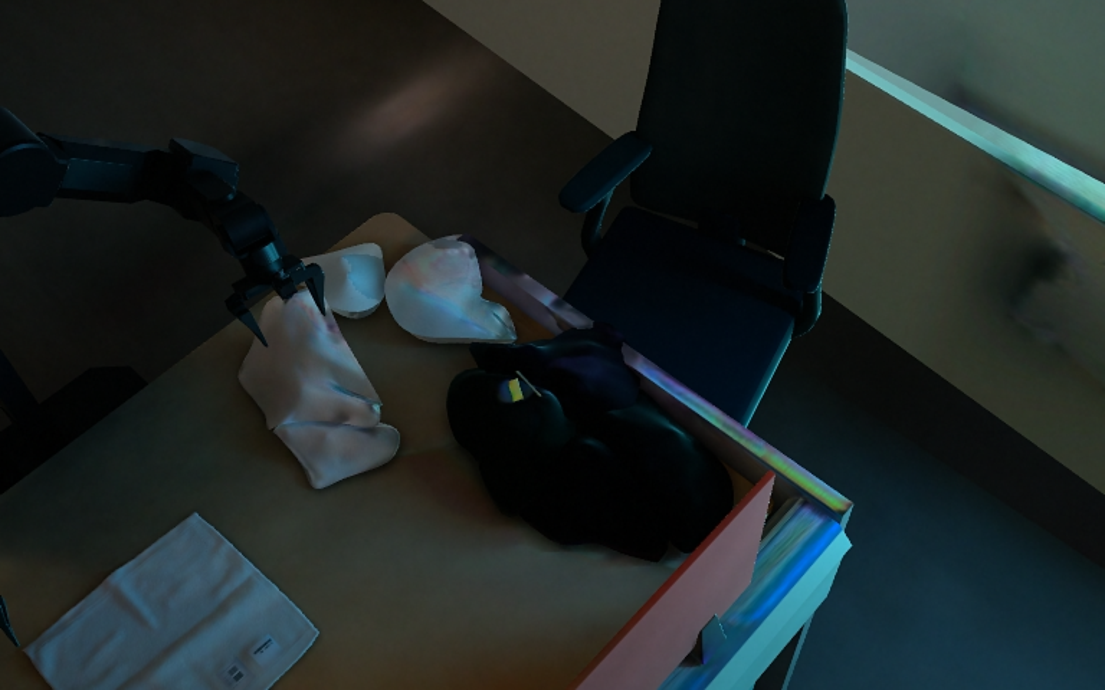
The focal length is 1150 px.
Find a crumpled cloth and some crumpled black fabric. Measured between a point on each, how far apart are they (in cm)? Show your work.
Crumpled cloth: at (295, 394), depth ≈ 181.0 cm
Crumpled black fabric: at (590, 505), depth ≈ 168.0 cm
Gap in the image plane ≈ 48.8 cm
Depth gap = 181.0 - 168.0 = 13.0 cm
Total distance = √(gap in the image plane² + depth gap²) = √(48.8² + 13.0²) = 50.5 cm
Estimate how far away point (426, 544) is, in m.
1.71
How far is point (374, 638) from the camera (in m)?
1.63
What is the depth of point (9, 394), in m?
1.96
